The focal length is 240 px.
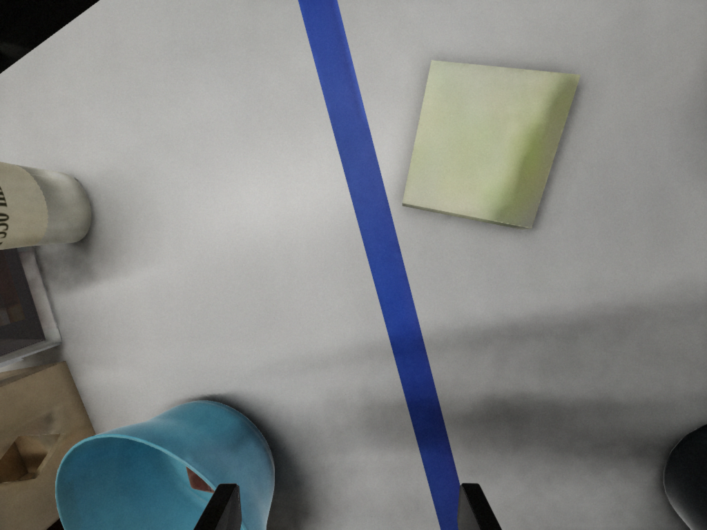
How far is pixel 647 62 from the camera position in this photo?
0.407 ft

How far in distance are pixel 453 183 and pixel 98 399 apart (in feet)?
1.317

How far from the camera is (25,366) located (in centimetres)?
27.5

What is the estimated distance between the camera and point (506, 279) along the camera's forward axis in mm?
155

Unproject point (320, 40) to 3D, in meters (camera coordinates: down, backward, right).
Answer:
(-0.143, -0.154, -0.021)

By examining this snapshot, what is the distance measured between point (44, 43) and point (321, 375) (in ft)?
1.155

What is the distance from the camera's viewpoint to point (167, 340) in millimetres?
224

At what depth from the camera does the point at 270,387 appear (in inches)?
8.22

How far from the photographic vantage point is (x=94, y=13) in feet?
0.600

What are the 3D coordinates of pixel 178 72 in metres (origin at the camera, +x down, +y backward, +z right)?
(-0.141, -0.177, -0.128)

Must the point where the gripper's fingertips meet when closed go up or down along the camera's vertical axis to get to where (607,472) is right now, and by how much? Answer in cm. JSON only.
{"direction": "down", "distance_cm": 4.9}

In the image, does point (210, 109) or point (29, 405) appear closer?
point (210, 109)

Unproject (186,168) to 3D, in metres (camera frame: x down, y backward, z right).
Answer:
(-0.076, -0.189, -0.131)

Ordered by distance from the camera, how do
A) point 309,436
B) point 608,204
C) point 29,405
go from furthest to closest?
1. point 29,405
2. point 309,436
3. point 608,204

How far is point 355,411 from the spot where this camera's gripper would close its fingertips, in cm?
9.2

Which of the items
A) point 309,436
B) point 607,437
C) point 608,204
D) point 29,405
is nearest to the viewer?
point 608,204

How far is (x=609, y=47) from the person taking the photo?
0.414 ft

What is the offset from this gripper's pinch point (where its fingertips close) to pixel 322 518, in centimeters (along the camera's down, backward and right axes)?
(14.2, -11.4, -2.7)

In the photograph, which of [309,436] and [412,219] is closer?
[412,219]

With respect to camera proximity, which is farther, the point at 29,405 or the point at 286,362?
the point at 29,405

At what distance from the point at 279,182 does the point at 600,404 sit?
26.2cm

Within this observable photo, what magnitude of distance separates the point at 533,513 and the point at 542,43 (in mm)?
310

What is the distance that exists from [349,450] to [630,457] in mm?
193

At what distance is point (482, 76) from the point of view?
13.1cm

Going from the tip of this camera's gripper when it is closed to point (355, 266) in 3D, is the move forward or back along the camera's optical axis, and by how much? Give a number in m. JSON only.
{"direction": "forward", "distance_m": 0.067}

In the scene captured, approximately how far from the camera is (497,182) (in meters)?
0.138

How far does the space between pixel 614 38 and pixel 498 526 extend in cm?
22.5
